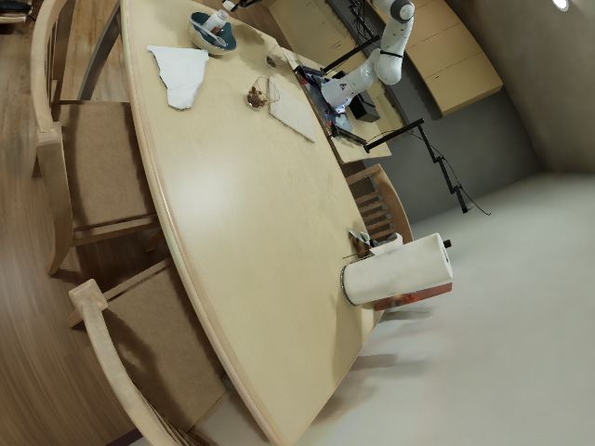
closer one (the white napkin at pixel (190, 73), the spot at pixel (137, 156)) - the white napkin at pixel (190, 73)
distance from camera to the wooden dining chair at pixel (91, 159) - 58.1 cm
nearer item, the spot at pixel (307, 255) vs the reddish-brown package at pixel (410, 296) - the spot at pixel (307, 255)
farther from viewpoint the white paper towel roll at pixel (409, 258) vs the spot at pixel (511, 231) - the spot at pixel (511, 231)
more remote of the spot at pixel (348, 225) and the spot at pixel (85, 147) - the spot at pixel (348, 225)
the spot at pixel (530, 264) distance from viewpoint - 79.0 cm
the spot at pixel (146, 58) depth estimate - 44.3 cm
